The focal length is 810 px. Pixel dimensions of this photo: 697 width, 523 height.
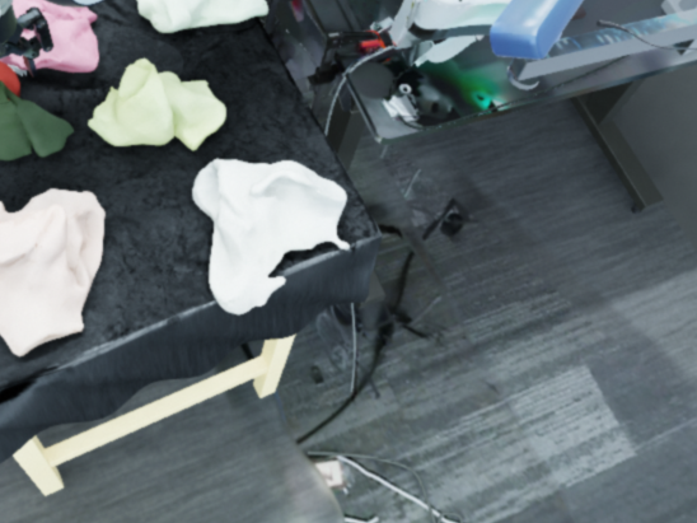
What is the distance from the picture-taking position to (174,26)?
1.196 m

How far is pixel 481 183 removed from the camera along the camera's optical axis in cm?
231.0

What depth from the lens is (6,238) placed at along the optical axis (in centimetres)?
95.4

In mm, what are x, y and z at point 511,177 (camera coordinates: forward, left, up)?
(2339, -476, 245)

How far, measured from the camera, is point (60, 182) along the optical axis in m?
1.099

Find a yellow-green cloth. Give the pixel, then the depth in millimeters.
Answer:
(174,111), 1118 millimeters

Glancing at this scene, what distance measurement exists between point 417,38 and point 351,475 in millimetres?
1052

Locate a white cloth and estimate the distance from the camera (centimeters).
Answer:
(253, 195), 105.6 centimeters

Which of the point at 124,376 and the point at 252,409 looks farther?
the point at 252,409

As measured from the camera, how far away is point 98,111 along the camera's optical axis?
3.692 feet

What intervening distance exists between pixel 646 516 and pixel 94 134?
1.577m

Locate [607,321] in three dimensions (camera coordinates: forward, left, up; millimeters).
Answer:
(2192, -701, -161)

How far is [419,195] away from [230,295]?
4.169 feet

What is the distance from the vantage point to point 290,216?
109.9 centimetres

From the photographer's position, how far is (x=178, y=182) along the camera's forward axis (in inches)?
44.50

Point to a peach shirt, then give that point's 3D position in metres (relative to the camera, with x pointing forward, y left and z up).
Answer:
(13, 260), at (0.945, 0.380, 0.003)

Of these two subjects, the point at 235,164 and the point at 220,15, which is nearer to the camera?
the point at 235,164

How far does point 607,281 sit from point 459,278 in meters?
0.431

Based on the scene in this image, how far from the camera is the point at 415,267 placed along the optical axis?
2.156m

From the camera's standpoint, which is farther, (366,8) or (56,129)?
(366,8)
